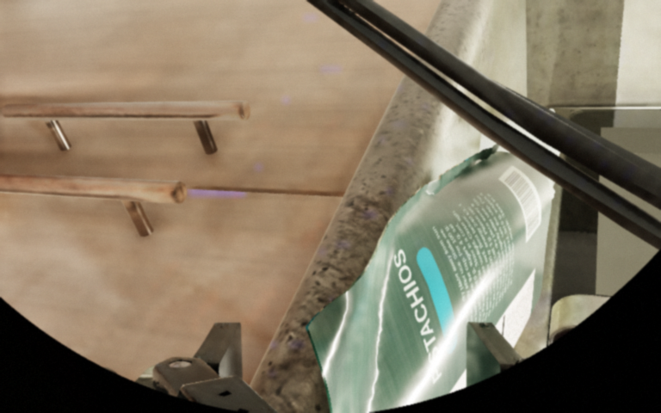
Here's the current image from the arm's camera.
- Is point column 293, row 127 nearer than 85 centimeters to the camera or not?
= yes
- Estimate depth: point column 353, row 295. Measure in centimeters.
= 17.3
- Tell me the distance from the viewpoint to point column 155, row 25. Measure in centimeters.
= 63.8
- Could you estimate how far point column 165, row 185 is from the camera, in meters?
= 0.321
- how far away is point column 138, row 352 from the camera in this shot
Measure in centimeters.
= 28.3
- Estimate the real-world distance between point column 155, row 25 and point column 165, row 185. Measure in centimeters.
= 37.5
